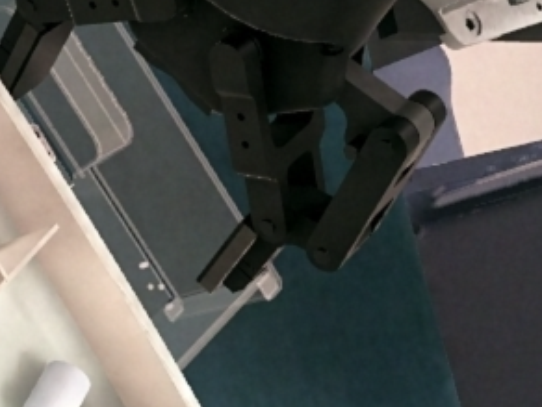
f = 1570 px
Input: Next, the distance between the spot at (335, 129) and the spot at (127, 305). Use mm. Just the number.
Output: 439
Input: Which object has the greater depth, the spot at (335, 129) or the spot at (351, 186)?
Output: spot at (335, 129)
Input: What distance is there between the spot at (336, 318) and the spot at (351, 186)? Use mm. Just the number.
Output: 418
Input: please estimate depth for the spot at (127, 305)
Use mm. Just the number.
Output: 473
